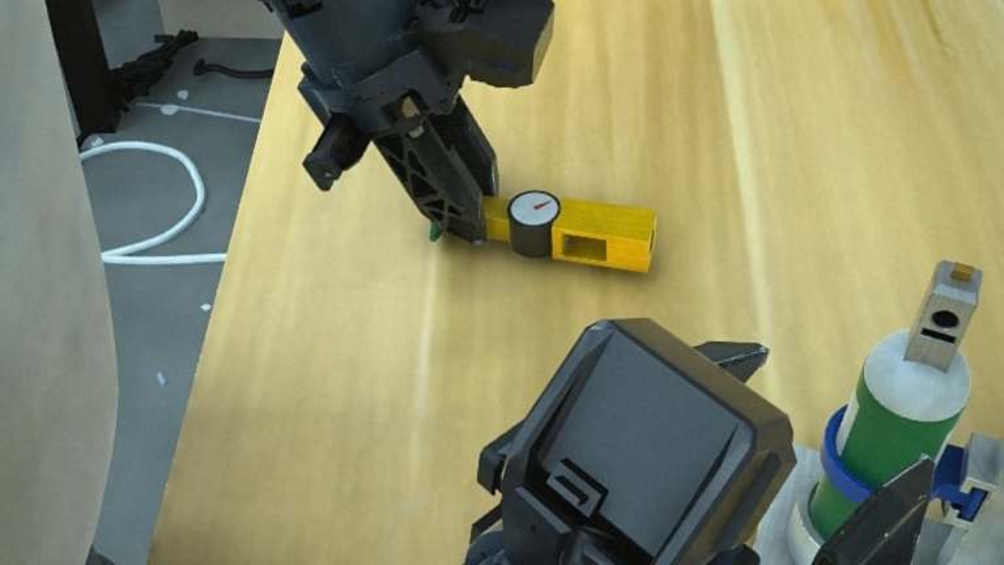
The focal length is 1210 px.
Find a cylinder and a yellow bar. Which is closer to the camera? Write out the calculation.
Cylinder: pixel (889, 391), depth ≈ 33.8 cm
Yellow bar: pixel (615, 238), depth ≈ 51.1 cm
Comparison: 33.8 < 51.1
Closer to the camera: cylinder
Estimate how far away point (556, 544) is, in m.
0.212
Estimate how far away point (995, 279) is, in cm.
53.2
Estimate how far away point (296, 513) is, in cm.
44.0
